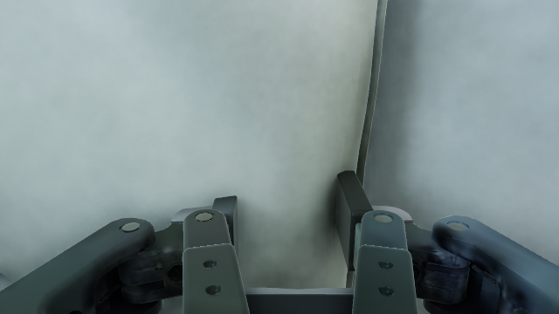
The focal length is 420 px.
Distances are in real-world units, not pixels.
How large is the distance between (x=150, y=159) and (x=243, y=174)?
29 mm

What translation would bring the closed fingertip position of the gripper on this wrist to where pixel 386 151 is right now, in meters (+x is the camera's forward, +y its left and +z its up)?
(0.041, -0.048, 0.018)

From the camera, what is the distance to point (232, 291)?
0.081 metres

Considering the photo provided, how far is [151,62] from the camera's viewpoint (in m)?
0.125

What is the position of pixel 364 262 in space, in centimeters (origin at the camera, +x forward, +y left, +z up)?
(9.0, -1.8, -2.3)

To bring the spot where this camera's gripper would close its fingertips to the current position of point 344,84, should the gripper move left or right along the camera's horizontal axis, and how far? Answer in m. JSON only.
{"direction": "right", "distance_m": 0.019}

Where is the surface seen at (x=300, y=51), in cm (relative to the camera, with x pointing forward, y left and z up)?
(13.8, -0.7, 3.4)

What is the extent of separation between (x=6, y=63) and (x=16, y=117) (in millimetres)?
15

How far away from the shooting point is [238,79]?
13.2 cm

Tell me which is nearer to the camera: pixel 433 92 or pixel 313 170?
pixel 313 170

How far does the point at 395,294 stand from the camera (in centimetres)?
8.0

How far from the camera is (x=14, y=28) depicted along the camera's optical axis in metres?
0.119

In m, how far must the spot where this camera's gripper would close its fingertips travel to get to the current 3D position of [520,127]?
0.097

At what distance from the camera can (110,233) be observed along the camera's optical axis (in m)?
0.110

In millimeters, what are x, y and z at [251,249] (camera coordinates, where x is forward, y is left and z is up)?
(145, 9, -32)

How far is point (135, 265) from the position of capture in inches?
4.36

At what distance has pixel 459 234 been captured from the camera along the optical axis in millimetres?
109

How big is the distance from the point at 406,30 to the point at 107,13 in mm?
126

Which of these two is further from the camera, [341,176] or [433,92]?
[433,92]

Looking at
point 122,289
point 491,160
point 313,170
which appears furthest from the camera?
point 491,160

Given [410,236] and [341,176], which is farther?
[341,176]

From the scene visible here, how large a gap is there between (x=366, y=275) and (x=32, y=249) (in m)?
0.104

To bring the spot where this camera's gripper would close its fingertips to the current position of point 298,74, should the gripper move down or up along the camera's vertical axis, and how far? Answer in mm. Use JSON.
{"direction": "up", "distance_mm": 42}

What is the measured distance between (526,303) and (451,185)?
10.5cm

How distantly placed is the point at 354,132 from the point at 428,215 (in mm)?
70

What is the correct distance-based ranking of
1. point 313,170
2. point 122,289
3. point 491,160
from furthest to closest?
point 491,160
point 313,170
point 122,289

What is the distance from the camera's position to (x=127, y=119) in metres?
0.127
